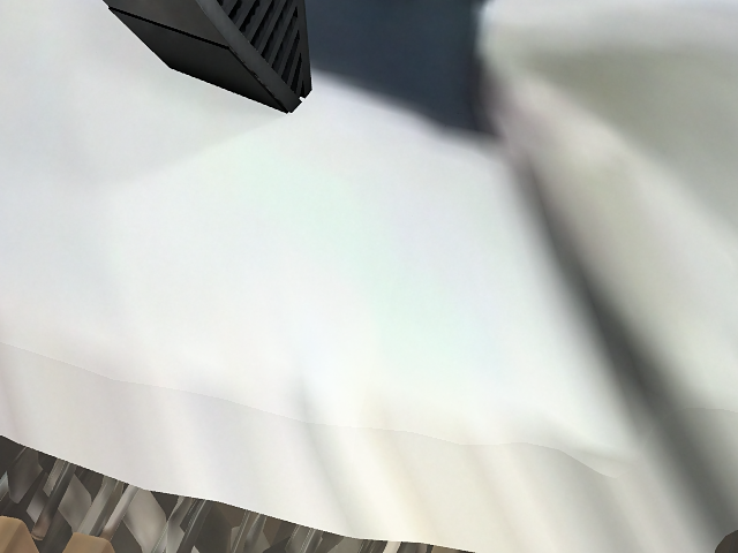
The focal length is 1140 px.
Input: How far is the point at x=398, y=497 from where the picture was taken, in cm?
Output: 15.2 cm
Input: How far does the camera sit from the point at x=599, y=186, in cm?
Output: 16.0 cm
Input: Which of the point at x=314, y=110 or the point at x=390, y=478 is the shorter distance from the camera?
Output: The point at x=390, y=478
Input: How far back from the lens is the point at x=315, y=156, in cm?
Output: 17.3 cm
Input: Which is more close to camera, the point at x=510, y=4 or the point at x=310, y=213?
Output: The point at x=310, y=213
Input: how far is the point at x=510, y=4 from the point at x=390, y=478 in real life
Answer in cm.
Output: 8.7 cm
